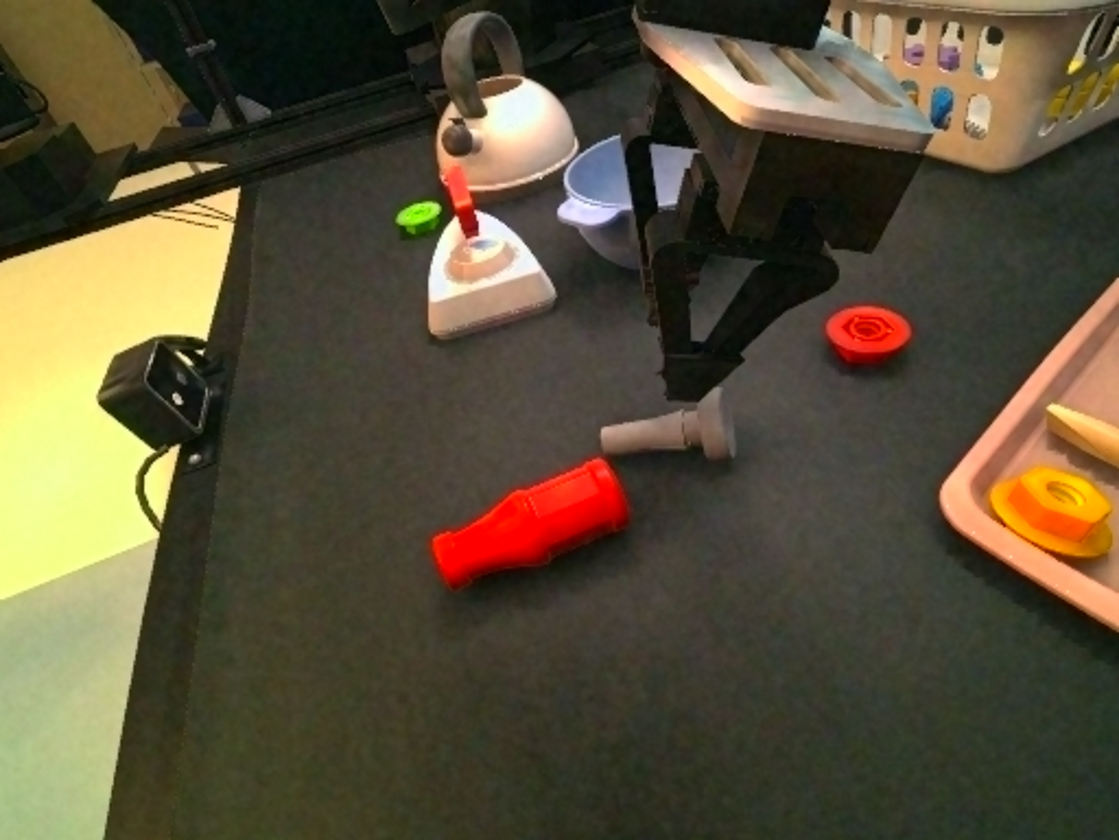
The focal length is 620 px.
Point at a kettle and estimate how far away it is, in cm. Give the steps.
Pixel: (532, 134)
Edge pixels: (508, 24), (508, 200)
Size in the image = 200 - 24 = 176 px
Actual size ≈ 14.0 cm
Depth = focal length * actual size / size in the image = 620 * 14.0 / 176 = 49.3 cm
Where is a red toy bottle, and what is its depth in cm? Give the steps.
Pixel: (495, 545)
Edge pixels: (439, 564), (622, 490)
Size in the image = sqrt((622 - 439)^2 + (564 - 490)^2) = 197 px
Actual size ≈ 7.4 cm
Depth = focal length * actual size / size in the image = 620 * 7.4 / 197 = 23.3 cm
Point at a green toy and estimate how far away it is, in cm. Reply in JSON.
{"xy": [418, 219], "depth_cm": 48.9}
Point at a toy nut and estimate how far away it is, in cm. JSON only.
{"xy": [1047, 499], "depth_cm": 20.8}
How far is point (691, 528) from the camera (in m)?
0.25
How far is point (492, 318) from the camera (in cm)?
37.9
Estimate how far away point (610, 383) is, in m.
0.33
